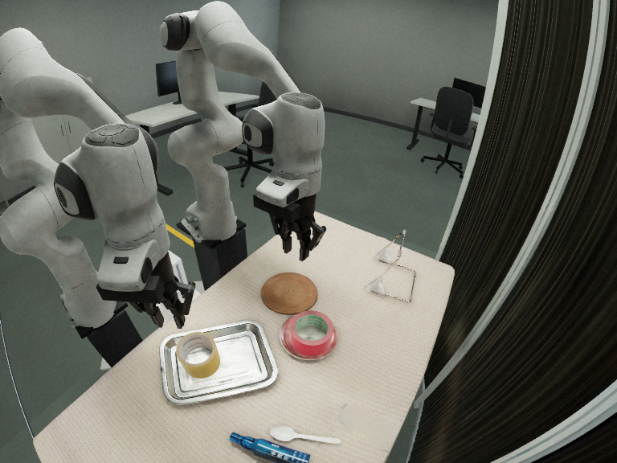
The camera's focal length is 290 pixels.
quick q: the white plastic spoon at (283, 435) under 68 cm from the cam? Yes or no? yes
quick q: pixel (224, 233) under 60 cm from the cam? Yes or no? no
quick q: pixel (221, 248) under 41 cm from the cam? Yes or no? no
quick q: the brown round woven coaster at (284, 294) under 200 cm from the cam? Yes or no? yes
quick q: the metal wire rack at (382, 256) under 200 cm from the cam? Yes or no? yes
quick q: the yellow tape at (199, 338) under 100 cm from the cam? Yes or no? yes
distance from the silver metal tray at (247, 354) to the white plastic spoon at (283, 435) (cm)? Digits only. 21.1
